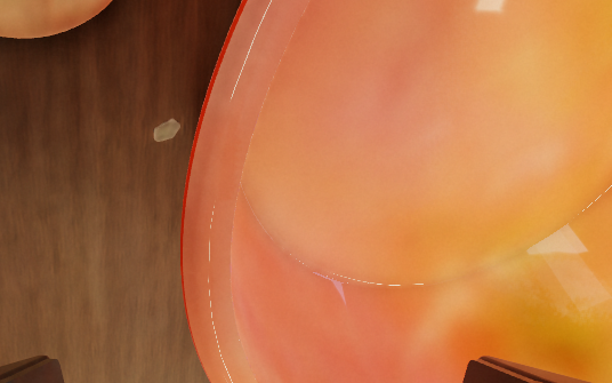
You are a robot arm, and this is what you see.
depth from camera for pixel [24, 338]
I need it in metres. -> 0.144 metres
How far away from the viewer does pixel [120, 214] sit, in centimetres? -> 13.7 centimetres
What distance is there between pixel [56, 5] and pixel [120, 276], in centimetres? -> 6.4 centimetres
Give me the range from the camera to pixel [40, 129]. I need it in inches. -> 4.7 inches
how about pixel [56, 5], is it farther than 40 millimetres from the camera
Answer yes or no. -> yes
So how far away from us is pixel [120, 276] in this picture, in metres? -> 0.145 metres
